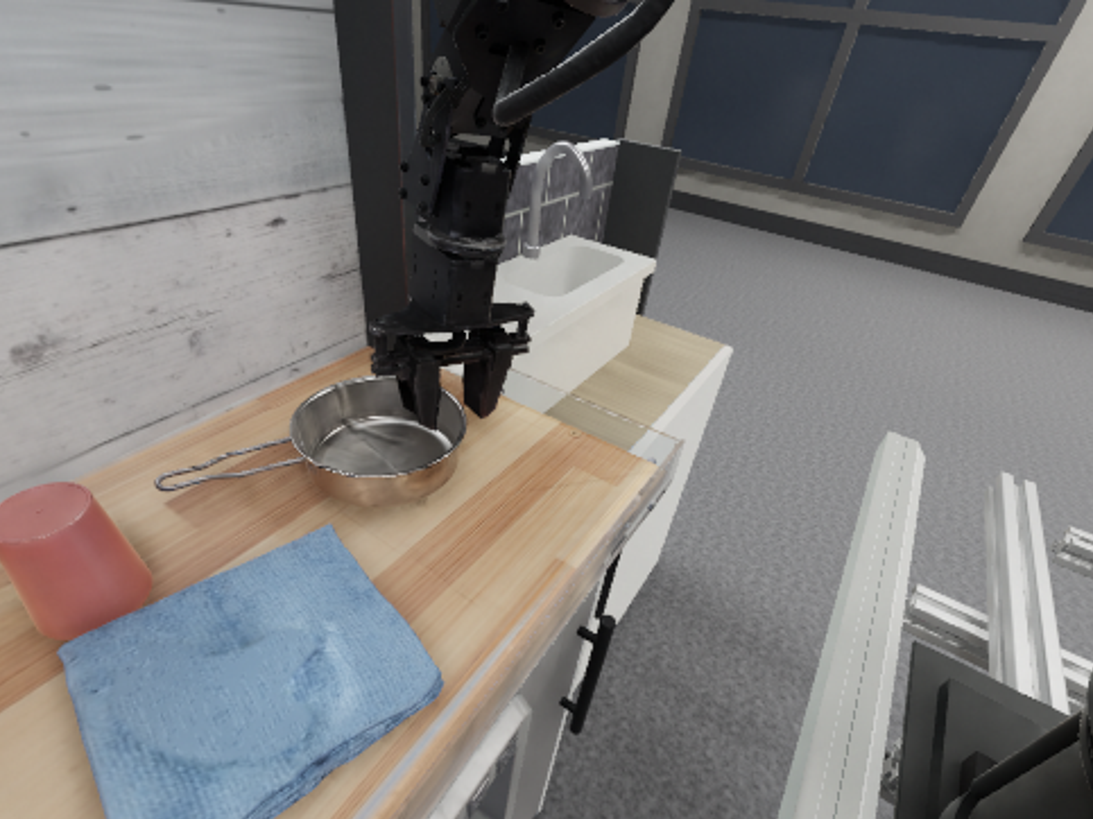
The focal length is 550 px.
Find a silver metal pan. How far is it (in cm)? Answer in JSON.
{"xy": [385, 467], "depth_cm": 32.1}
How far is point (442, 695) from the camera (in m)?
0.219
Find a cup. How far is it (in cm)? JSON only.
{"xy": [69, 546], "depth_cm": 20.4}
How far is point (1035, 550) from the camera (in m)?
0.313
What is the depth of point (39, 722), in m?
0.198
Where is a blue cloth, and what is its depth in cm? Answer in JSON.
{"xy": [245, 673], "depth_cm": 20.9}
